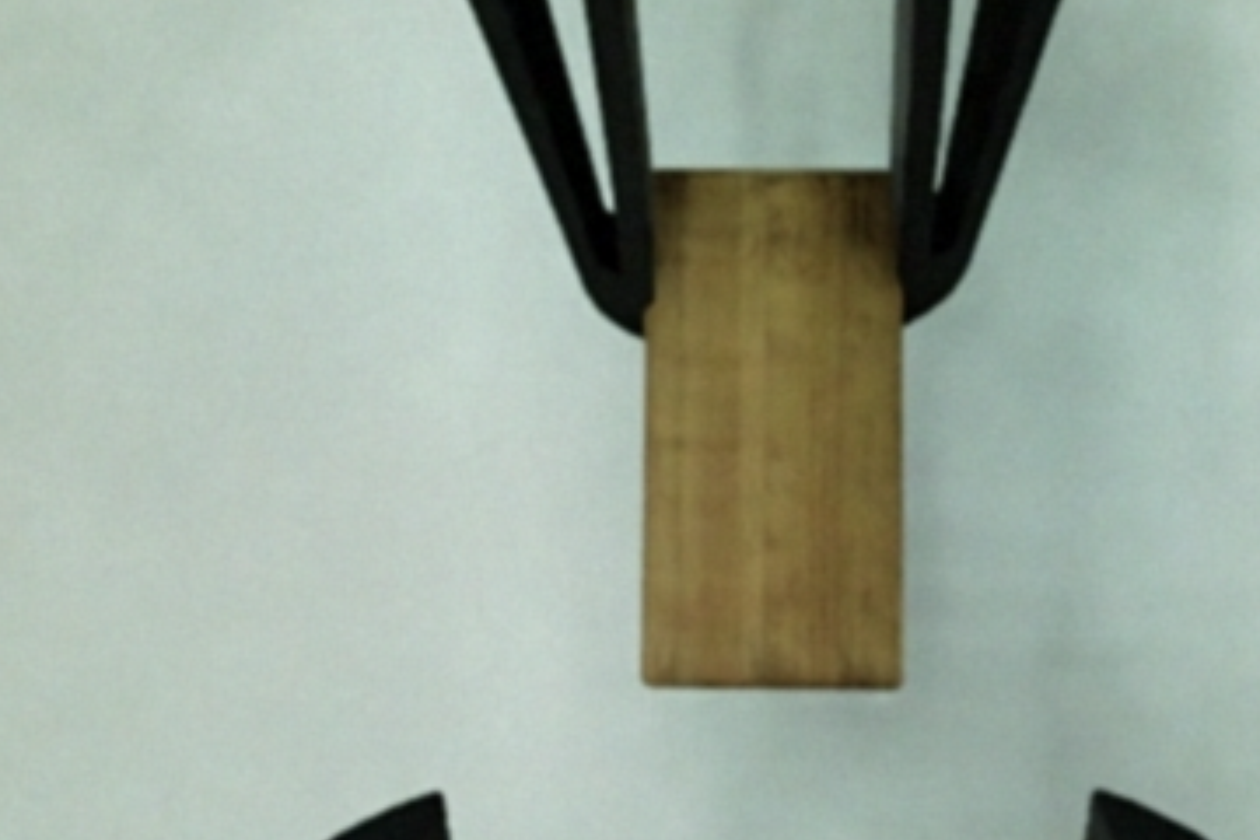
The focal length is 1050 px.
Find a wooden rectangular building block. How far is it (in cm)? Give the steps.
Location: (810, 568)
Edge pixels: (771, 168), (771, 688)
Size in the image = 688 − 168 = 520 px
Physical size ≈ 5.9 cm
Distance = focal length × physical size ÷ size in the image = 1050 × 5.9 ÷ 520 = 11.9 cm
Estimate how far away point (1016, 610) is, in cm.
20.1
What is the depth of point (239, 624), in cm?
20.1
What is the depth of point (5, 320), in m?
0.204
